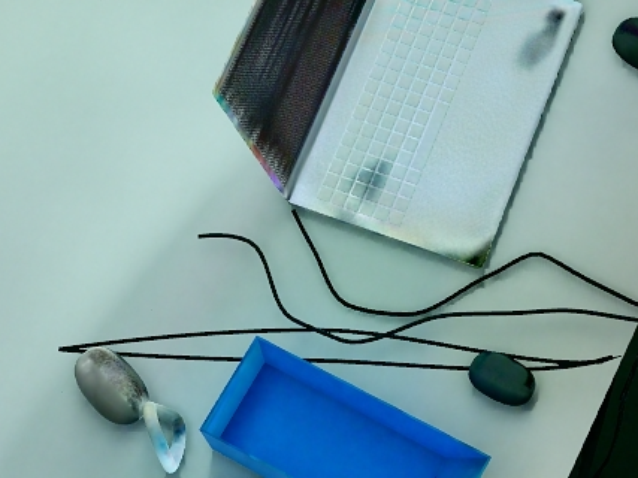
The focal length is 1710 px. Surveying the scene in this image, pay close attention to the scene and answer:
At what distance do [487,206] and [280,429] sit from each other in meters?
0.35

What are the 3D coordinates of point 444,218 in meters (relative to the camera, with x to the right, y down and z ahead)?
(0.144, -0.023, 1.971)

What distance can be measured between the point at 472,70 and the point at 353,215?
231 mm

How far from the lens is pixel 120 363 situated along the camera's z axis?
1.90 m

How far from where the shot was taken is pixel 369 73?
2043 millimetres

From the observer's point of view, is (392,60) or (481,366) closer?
(481,366)

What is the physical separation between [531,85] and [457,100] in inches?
3.47

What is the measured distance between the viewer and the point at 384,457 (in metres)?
1.89

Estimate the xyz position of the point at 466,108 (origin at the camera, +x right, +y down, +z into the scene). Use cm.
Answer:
(17.4, -15.4, 201.9)

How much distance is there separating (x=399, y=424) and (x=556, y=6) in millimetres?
556

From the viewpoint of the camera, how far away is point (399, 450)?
1.89m

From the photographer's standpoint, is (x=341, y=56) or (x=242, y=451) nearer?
(x=242, y=451)

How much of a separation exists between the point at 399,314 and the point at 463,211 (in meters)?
0.14

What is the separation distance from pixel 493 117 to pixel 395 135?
0.12 meters

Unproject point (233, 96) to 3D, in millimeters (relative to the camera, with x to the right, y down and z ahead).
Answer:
(-90, -151, 1809)

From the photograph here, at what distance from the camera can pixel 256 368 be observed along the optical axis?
1913mm

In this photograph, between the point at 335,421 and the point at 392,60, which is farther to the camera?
the point at 392,60

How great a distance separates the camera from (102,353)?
6.244 ft

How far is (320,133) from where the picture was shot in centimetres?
201.9

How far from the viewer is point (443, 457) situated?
188.3 cm

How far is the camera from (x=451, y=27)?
81.02 inches
